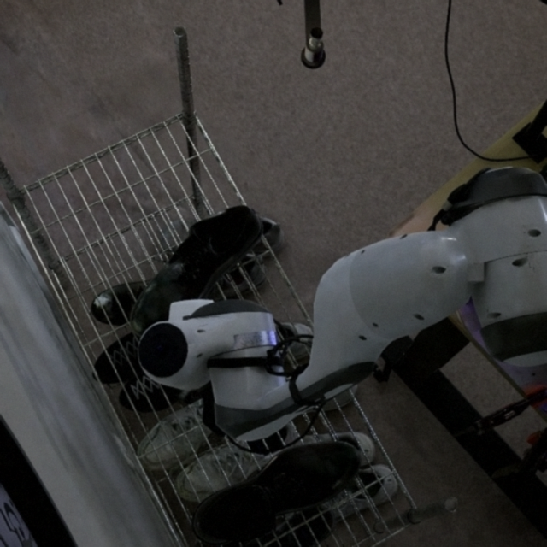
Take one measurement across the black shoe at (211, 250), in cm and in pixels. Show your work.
True size ≈ 30.4 cm
Opposite edges: (130, 318), (258, 212)
Size in pixels = sqrt((258 - 130)^2 + (318 - 212)^2) = 166 px
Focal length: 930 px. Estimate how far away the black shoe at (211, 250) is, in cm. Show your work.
Depth = focal length * true size / size in pixels = 930 * 30.4 / 166 = 170.3 cm
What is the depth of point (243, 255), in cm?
177.2
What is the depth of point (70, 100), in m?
2.522
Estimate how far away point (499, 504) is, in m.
2.242
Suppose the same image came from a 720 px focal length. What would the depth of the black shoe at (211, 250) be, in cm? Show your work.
Depth = focal length * true size / size in pixels = 720 * 30.4 / 166 = 131.9 cm
